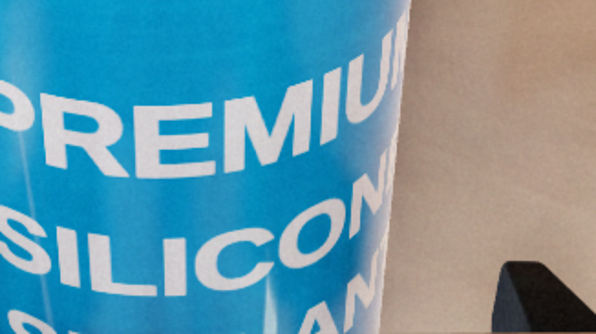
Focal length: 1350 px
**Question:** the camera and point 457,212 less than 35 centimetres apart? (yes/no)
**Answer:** yes

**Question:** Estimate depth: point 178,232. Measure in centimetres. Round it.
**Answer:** 12 centimetres

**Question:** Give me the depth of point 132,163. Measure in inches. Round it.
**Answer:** 4 inches

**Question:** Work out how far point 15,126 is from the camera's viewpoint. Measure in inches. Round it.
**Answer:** 4 inches

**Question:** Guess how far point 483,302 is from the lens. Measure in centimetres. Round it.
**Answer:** 18 centimetres

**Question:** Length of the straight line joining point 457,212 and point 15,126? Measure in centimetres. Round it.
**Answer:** 7 centimetres

